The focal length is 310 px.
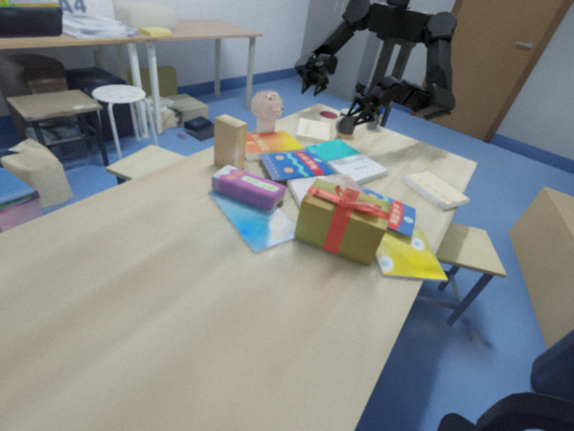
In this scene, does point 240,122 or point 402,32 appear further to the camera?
point 402,32

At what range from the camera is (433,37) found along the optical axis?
1.37 m

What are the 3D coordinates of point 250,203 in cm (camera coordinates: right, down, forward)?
(-10.6, -3.3, 90.6)

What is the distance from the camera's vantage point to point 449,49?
137.2 centimetres

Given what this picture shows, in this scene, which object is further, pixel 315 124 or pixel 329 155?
pixel 315 124

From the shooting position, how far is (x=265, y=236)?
0.81 m

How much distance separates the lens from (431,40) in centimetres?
137.5

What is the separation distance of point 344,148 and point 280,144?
0.27 metres

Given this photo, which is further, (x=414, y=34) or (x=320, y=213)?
(x=414, y=34)

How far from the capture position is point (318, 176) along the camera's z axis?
1047 mm

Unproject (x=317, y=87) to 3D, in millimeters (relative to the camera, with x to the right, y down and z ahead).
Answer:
(134, -567, 1393)

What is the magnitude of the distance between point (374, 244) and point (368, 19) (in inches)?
50.77

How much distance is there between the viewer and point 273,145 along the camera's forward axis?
117.1 cm

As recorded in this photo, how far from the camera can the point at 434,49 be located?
4.486 feet

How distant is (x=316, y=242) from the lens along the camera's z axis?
808 millimetres

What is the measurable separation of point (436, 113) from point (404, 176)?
1.265 ft

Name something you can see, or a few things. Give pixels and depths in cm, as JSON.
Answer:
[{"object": "beige notebook", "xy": [322, 130], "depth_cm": 137.7}, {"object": "light blue booklet", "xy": [240, 212], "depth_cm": 86.7}, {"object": "gold gift box", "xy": [318, 224], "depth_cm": 77.4}, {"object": "beige upright box", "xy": [229, 137], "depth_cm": 96.6}, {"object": "potted flower plant", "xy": [268, 111], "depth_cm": 118.8}, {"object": "teal book", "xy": [326, 152], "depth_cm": 121.2}]

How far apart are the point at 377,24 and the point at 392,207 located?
1040 mm
